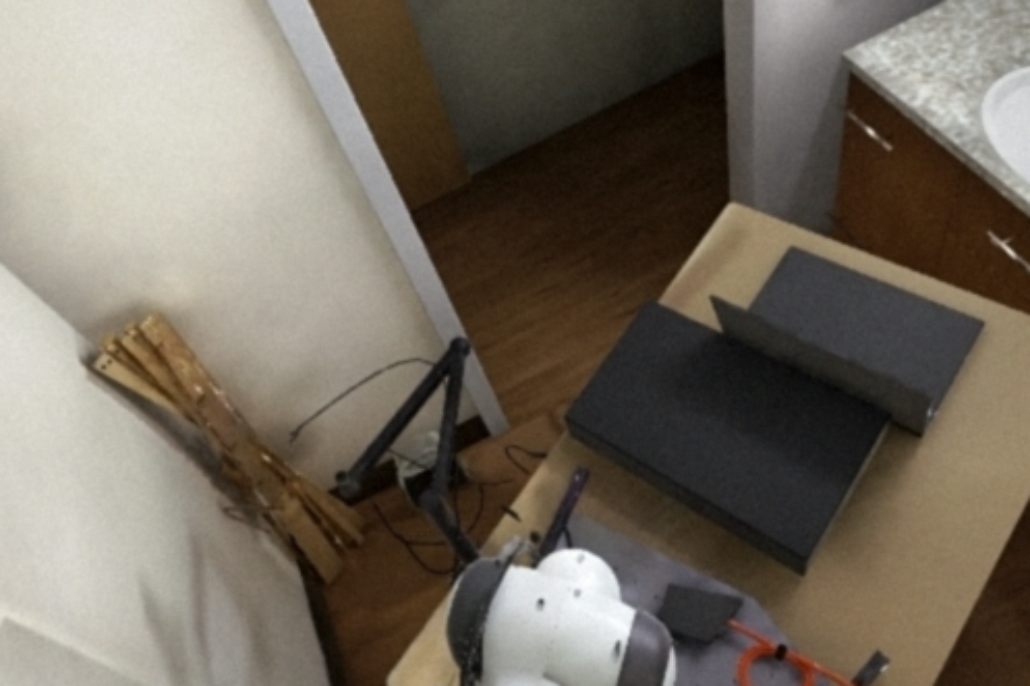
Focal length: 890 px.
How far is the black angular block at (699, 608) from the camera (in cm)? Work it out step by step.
Physical size ≈ 8.1 cm
Endpoints: (690, 639), (706, 590)
Apparent size = √((706 - 690)² + (639 - 590)²) = 52 px
Depth = focal length × physical size / apparent size = 890 × 8.1 / 52 = 138.6 cm
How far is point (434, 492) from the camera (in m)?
1.357
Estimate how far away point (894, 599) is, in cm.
140.6
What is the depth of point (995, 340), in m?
1.597
